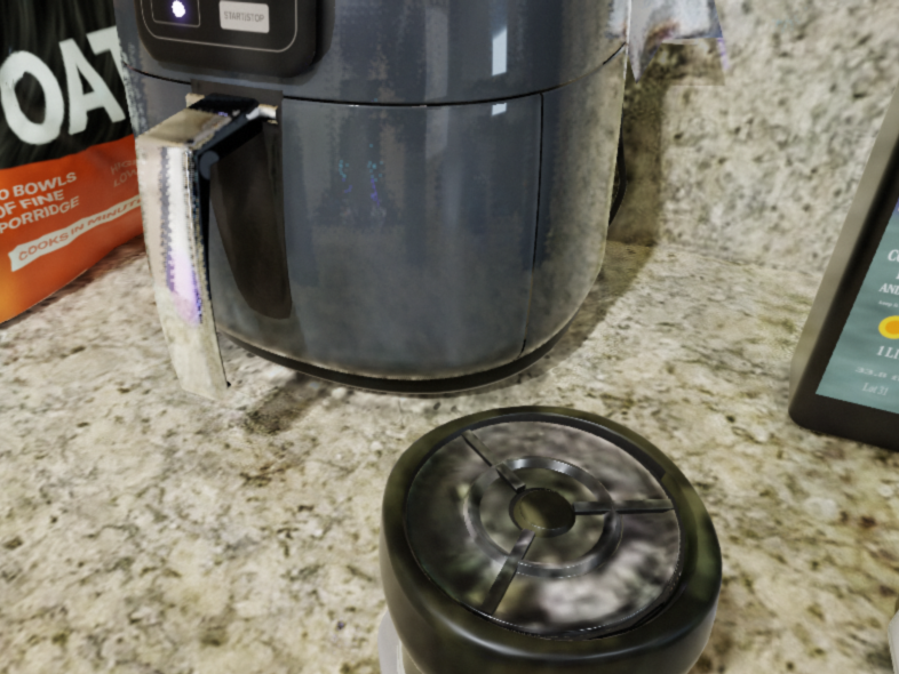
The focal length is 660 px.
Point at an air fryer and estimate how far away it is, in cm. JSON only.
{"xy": [375, 245], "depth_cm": 30.3}
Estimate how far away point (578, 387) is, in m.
0.398
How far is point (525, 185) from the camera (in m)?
0.307
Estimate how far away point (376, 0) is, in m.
0.253
